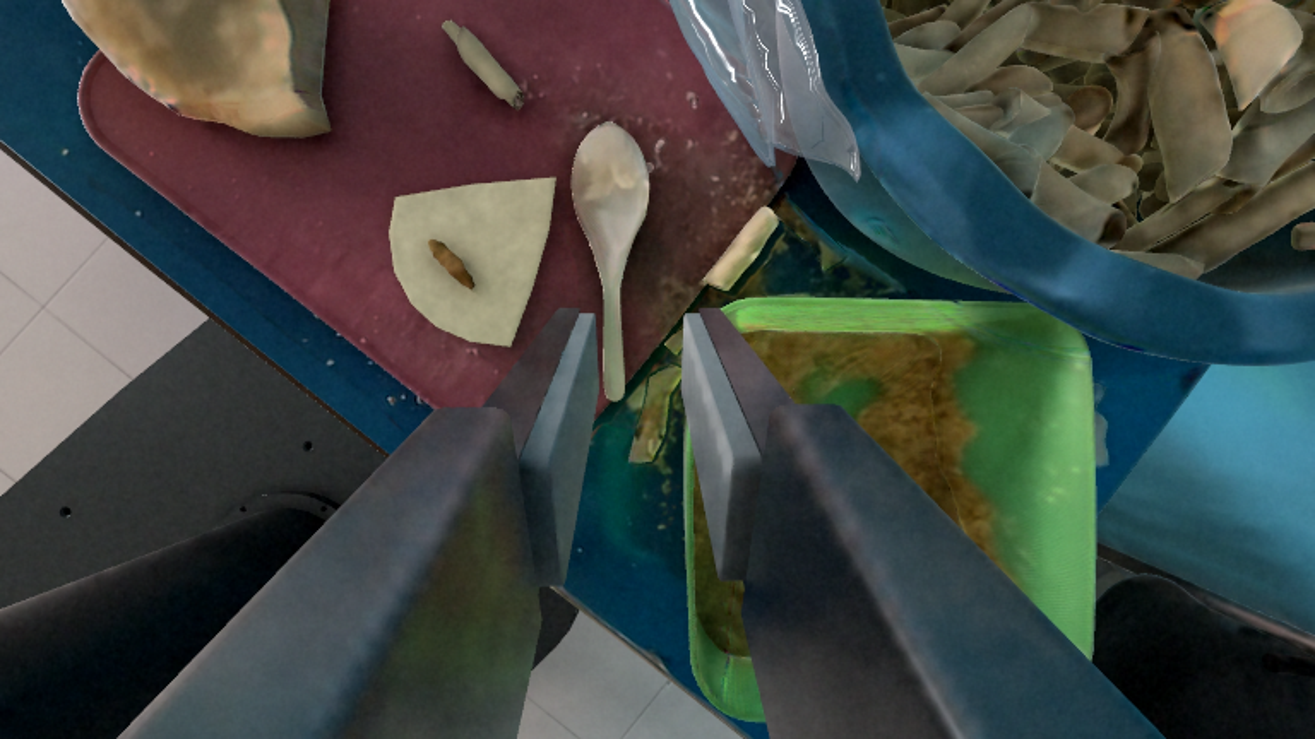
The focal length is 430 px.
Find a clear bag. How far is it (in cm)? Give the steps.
Position in the image: (745, 64)
Edge pixels: (726, 106), (819, 68)
Size in the image = √((819 − 726)² + (106 − 68)²) = 100 px
Actual size ≈ 2.2 cm
Distance = focal length × actual size ÷ size in the image = 430 × 2.2 ÷ 100 = 9.5 cm
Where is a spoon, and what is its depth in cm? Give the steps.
Position in the image: (618, 158)
Edge pixels: (610, 121), (610, 399)
Size in the image = 399 − 121 = 278 px
Actual size ≈ 11.3 cm
Distance = focal length × actual size ÷ size in the image = 430 × 11.3 ÷ 278 = 17.5 cm
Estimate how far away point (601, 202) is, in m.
0.176
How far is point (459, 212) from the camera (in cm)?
17.3
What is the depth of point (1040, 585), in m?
0.143
